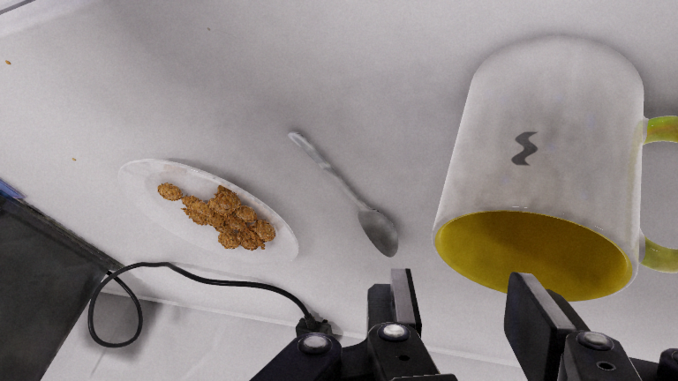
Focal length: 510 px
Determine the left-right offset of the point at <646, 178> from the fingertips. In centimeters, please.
right: 13.0 centimeters
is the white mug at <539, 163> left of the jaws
no
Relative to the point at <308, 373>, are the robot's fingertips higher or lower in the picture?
higher
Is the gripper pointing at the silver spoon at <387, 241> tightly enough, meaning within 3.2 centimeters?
no
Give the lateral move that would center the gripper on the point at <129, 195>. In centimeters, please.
left: 27.1 centimeters
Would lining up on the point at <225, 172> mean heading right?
no
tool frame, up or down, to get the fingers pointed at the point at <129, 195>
down
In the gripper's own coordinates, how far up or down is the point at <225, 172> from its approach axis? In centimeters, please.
down: 2.5 centimeters
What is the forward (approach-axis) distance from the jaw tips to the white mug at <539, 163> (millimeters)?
about 43 millimeters
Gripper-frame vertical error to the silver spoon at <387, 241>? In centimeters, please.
down: 7.8 centimeters
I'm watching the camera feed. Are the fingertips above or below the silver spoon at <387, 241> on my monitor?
below
